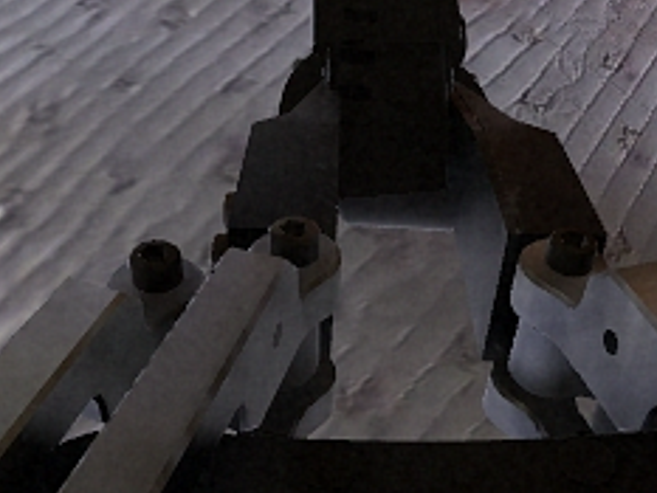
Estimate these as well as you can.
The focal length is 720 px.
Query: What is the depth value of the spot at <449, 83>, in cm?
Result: It's about 12.1 centimetres away.
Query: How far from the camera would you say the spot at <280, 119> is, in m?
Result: The camera is 0.102 metres from the spot at <280, 119>.
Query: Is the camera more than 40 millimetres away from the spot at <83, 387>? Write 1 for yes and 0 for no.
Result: 1
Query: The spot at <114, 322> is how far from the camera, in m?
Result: 0.056 metres.
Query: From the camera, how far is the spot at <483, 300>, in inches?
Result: It's 3.6 inches away.
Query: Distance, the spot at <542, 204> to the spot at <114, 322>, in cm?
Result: ~5.3 centimetres
